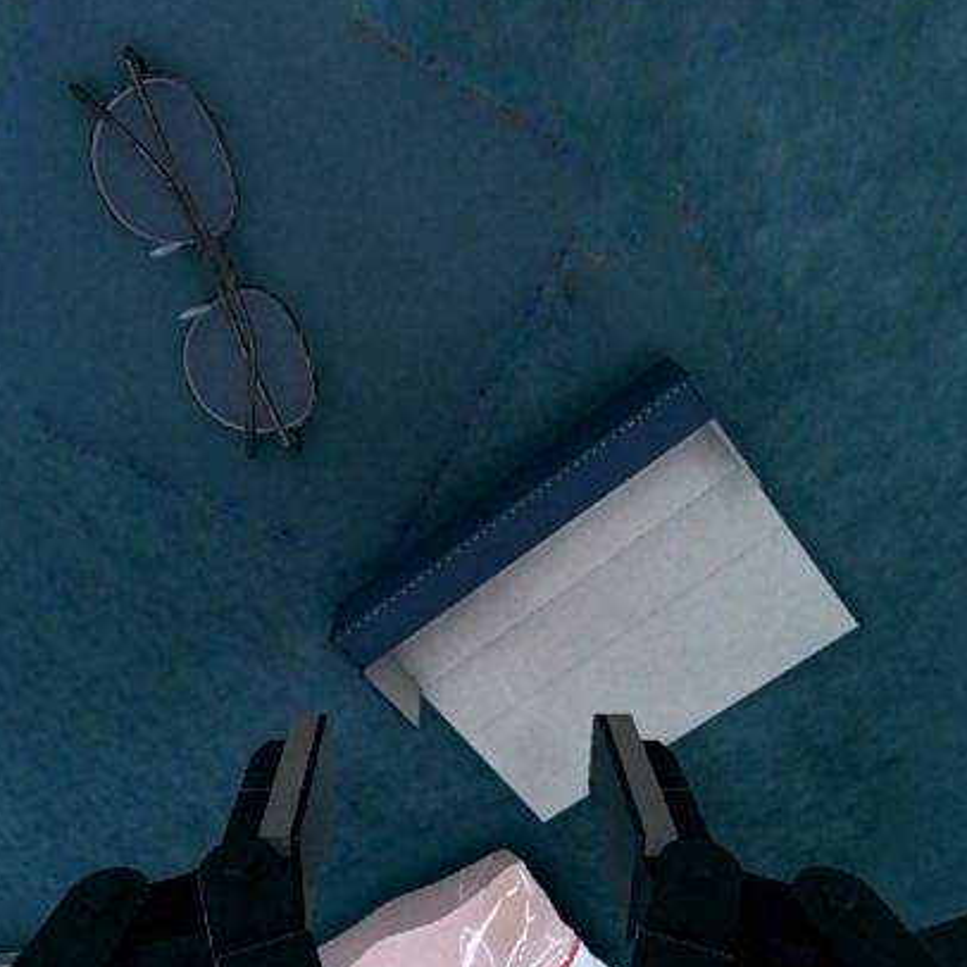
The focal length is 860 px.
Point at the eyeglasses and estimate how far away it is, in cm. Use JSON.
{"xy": [244, 375], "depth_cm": 30.2}
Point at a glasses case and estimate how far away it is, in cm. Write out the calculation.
Pixel: (653, 632)
Edge pixels: (450, 726), (771, 485)
Span in the image = sqrt((771 - 450)^2 + (726 - 485)^2) = 401 px
Physical span: about 15.6 cm
Depth = focal length * physical span / span in the image = 860 * 15.6 / 401 = 33.5 cm
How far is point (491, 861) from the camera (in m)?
0.372
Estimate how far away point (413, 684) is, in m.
0.342
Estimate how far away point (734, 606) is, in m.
0.331
